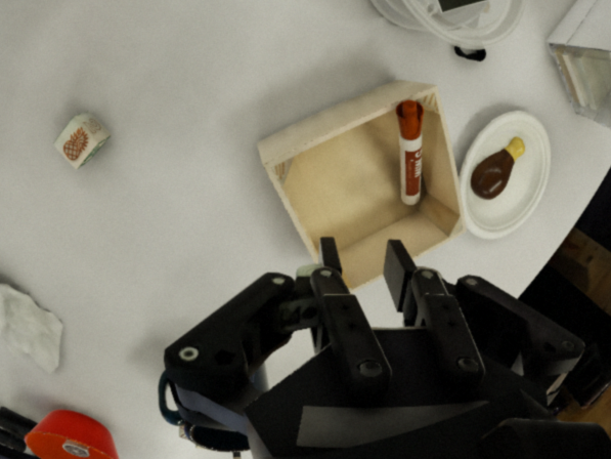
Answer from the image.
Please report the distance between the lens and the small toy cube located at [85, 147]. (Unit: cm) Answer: 19.7 cm or so.
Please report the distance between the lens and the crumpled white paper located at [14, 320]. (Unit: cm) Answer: 25.4 cm or so.
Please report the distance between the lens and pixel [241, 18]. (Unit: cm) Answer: 20.6 cm or so.
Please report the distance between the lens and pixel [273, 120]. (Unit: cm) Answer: 24.9 cm or so.
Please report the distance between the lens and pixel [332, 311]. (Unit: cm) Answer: 9.2 cm or so.
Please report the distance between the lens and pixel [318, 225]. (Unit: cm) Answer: 29.7 cm or so.
